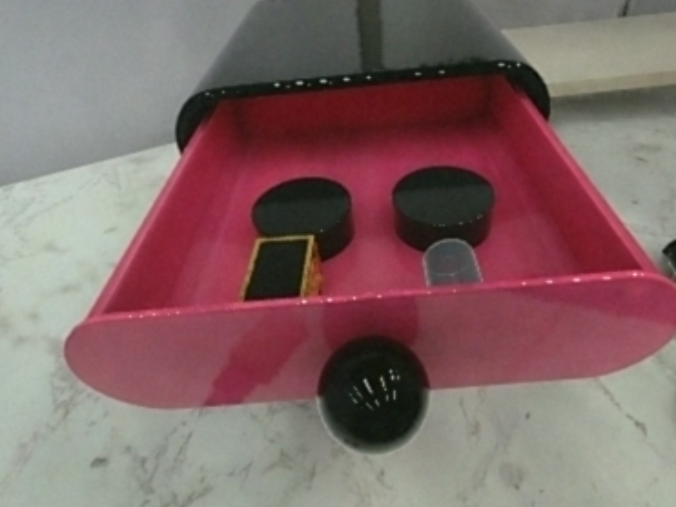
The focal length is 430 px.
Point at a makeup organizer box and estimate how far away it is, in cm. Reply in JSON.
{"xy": [573, 300], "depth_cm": 11.5}
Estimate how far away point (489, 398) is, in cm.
27.3
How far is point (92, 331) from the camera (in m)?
0.116
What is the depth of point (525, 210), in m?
0.199
